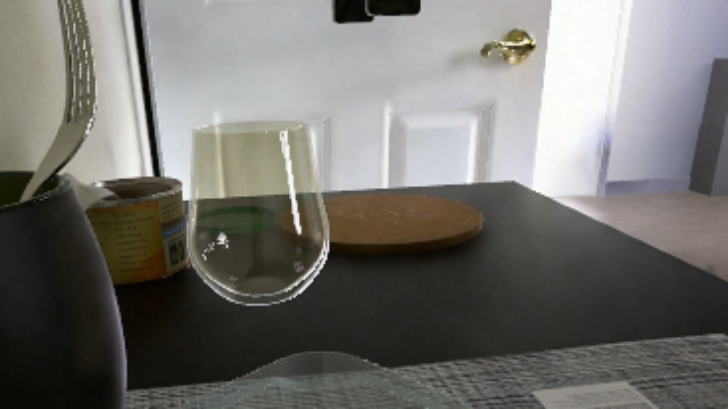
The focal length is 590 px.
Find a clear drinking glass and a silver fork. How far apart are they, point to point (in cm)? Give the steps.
Clear drinking glass: pixel (276, 239), depth ≈ 33.8 cm
Silver fork: pixel (82, 40), depth ≈ 19.6 cm
Gap in the image plane ≈ 8.1 cm
Depth gap = 33.8 − 19.6 = 14.2 cm
Distance = √(gap in the image plane² + depth gap²) = √(8.1² + 14.2²) = 16.3 cm
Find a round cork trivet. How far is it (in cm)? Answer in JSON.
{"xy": [393, 215], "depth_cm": 53.6}
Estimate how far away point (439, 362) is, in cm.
29.8
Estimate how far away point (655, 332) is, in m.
0.317
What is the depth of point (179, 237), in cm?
43.8
